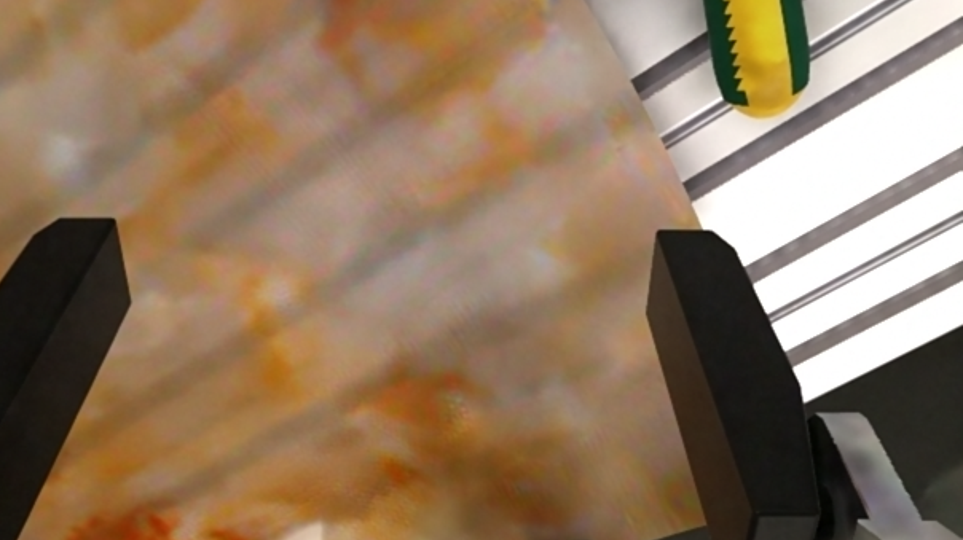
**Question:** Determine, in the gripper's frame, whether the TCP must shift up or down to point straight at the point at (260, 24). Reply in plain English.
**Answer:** To aim directly at the point at (260, 24), the end effector must shift, in its own frame, down.

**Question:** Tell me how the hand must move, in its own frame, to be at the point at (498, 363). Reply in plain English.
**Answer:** Head 2.5 cm to the right, 12.5 cm down and 13.4 cm forward.

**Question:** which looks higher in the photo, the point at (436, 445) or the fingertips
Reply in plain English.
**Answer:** The fingertips are higher in the photo.

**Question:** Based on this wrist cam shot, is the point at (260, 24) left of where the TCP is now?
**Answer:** Yes.

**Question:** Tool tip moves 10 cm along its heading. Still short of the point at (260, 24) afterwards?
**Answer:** Yes.

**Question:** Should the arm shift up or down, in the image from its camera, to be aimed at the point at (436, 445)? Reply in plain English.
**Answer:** Move down in the image.

